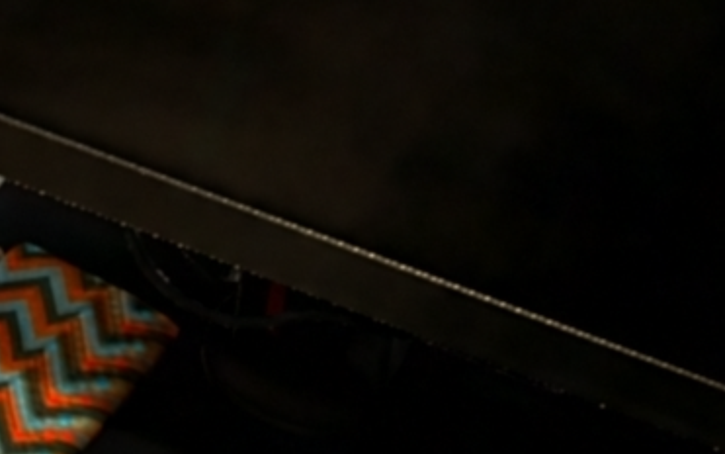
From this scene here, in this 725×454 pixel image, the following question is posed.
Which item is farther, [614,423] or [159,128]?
[614,423]

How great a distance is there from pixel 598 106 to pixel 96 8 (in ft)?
0.537

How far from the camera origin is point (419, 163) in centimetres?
77.7

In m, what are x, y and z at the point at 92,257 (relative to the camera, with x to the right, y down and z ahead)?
(-0.106, 0.012, 0.989)

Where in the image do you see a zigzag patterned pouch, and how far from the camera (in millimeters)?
[16,402], 910 millimeters

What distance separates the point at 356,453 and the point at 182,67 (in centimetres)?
19.8

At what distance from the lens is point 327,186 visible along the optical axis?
79.3cm

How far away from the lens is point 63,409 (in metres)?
0.912

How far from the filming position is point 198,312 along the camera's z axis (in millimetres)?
923

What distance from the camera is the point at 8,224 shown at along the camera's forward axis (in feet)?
3.272

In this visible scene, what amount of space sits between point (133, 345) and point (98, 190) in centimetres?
13.1

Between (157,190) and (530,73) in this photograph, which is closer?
(530,73)

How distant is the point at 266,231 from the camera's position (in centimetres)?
80.6

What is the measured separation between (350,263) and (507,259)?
5.2 centimetres

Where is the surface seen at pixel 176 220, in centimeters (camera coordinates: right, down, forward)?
(-6.0, -0.2, 81.6)

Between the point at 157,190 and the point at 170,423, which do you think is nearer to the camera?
the point at 157,190

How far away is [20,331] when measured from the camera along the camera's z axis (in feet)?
3.076

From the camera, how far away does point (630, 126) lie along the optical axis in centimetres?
74.5
